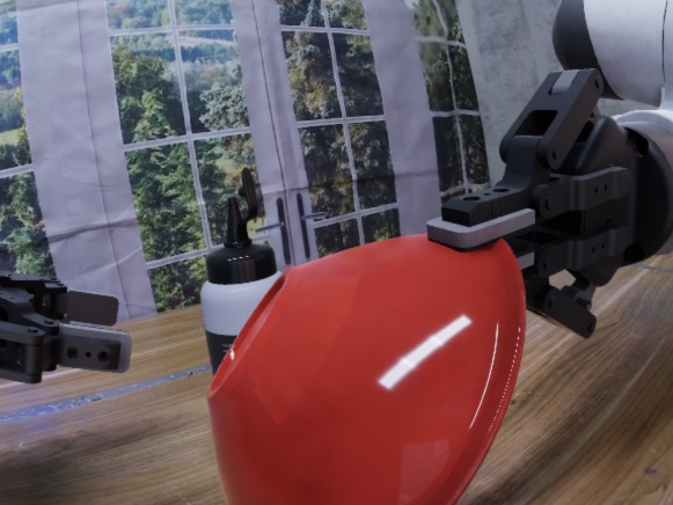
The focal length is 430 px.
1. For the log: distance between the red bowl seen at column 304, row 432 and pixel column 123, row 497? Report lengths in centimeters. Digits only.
24.3
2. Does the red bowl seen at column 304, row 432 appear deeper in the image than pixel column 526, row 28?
no
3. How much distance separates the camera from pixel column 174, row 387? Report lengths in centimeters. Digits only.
42.7
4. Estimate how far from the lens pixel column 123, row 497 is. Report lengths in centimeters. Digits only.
25.2
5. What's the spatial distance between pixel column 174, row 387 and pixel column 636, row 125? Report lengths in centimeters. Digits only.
46.2
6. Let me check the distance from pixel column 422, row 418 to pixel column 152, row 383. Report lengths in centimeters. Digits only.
42.0
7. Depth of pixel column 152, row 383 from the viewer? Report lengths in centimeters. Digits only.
43.5
